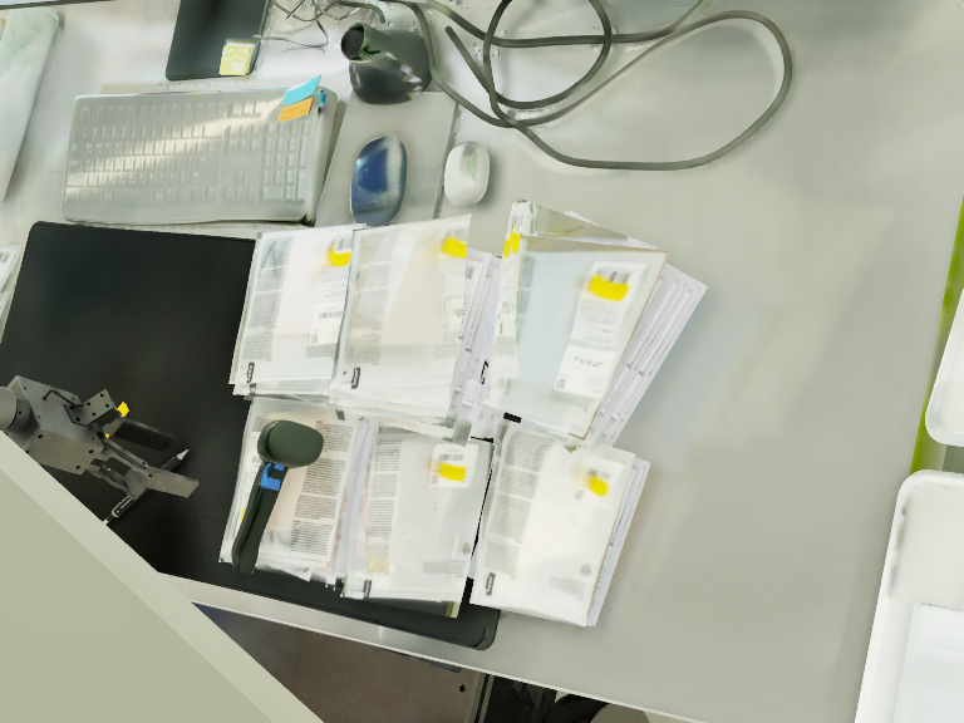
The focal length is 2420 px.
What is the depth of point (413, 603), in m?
2.436
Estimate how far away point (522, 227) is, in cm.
237.4
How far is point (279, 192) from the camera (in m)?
2.728
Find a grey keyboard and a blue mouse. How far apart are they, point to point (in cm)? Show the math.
Grey keyboard: pixel (219, 131), depth ≈ 280.2 cm
Blue mouse: pixel (380, 177), depth ≈ 261.1 cm
Gap in the image plane ≈ 20.7 cm
Depth gap = 280.2 − 261.1 = 19.1 cm
Total distance = √(gap in the image plane² + depth gap²) = √(20.7² + 19.1²) = 28.2 cm
